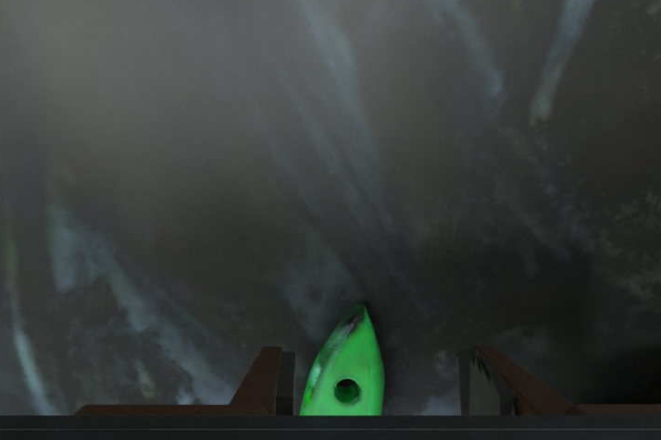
For the spot at (x=647, y=50), what's the left/right correction for the gripper?
Answer: 3.1 inches to the right, approximately.
Out of the spot at (x=227, y=24) and the green paintbrush seen at (x=330, y=367), which is closer to the end effector?
Answer: The green paintbrush seen at (x=330, y=367) is nearer.
Which way should you move, and how far in each direction, so you point directly at the spot at (x=473, y=112)?
Answer: Needs 1.2 inches to the right and 2.7 inches up to point at the spot at (x=473, y=112).
How far past the fingertips, in the pointing direction, is the spot at (x=647, y=50)?
Answer: Around 1.8 inches to go.
Estimate the camera's range to the spot at (x=473, y=112).
Answer: I'd estimate 8.7 inches.
